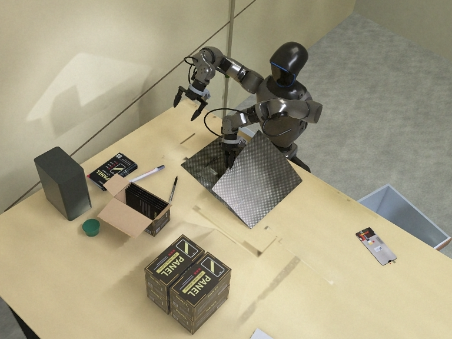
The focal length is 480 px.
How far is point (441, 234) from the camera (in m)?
2.380
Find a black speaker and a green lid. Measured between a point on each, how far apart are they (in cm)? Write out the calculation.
Black speaker: at (75, 196), depth ≈ 165.5 cm
Green lid: at (93, 228), depth ≈ 166.0 cm
Difference across the image ≈ 12.7 cm
Depth difference = 166.0 − 165.5 = 0.5 cm
Straight-line distance = √(difference across the image² + depth difference²) = √(12.7² + 0.5²) = 12.7 cm
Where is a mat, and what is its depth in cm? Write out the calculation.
Location: (250, 187)
Opposite edges: (216, 198), (271, 142)
Apparent span = √((271 − 216)² + (198 − 142)²) = 78 px
Real span ≈ 32.0 cm
Distance = focal length × real span ÷ apparent span = 480 × 32.0 ÷ 78 = 196.9 cm
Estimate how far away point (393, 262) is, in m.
1.681
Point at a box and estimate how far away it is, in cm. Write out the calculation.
Location: (209, 284)
Opposite edges: (178, 308), (222, 261)
Apparent span = √((222 − 178)² + (308 − 261)²) = 64 px
Real span ≈ 18.6 cm
Distance = focal length × real span ÷ apparent span = 480 × 18.6 ÷ 64 = 139.5 cm
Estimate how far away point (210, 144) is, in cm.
202.1
